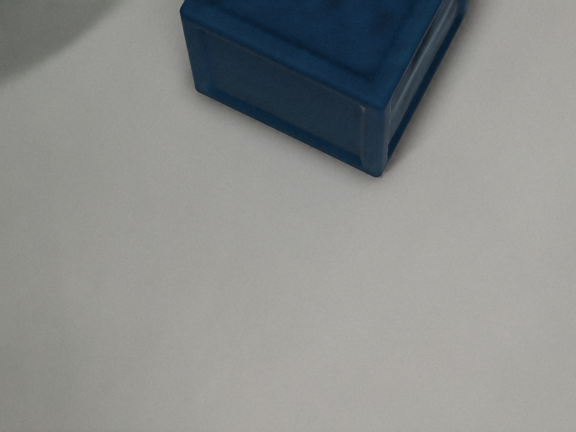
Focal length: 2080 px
> Tell me the distance between the camera and the spot at <553, 429>. (Unit: centimeters) Answer in JSON.
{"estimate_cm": 51.4}
> the depth at the spot at <408, 210> in centimeters? Answer in JSON.
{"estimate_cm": 53.1}
> If I'm looking through this camera, how far away is the spot at <312, 93> in centimeters? Answer in JSON.
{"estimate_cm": 50.0}
